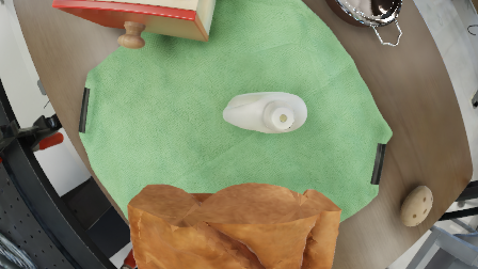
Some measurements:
Seen from the camera, the spotted potato lies at a depth of 8.0 inches.
At its longest, the white detergent bottle measures roughly 2.4 inches.
